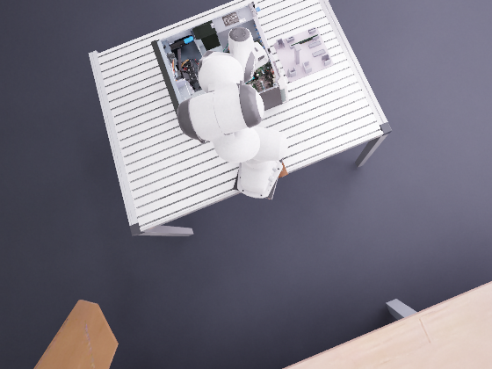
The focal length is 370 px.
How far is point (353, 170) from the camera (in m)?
2.366
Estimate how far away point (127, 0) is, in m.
2.742
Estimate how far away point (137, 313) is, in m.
2.258
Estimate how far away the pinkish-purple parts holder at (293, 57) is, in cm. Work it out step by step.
Real size ≈ 22.1 cm
Opposite edges: (281, 62), (324, 44)
Size in pixels = sqrt((324 - 281)^2 + (62 - 44)^2) = 47 px
Depth = focal length * real size / size in pixels = 370 * 22.1 / 47 = 174.0 cm
